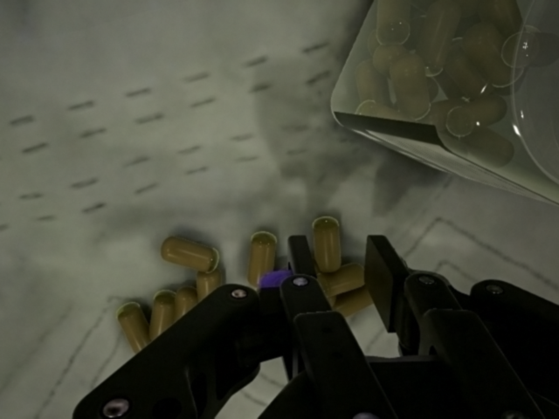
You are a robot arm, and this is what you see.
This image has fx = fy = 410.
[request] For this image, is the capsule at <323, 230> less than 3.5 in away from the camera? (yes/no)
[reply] no
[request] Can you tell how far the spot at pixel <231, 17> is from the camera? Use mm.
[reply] Close to 162 mm.
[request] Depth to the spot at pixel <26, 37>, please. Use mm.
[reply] I'd say 155 mm.
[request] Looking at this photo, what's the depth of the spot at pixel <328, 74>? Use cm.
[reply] Estimated at 17.6 cm.
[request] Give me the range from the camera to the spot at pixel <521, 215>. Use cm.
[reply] 20.2 cm or so.
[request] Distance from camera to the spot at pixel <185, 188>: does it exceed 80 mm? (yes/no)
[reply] yes
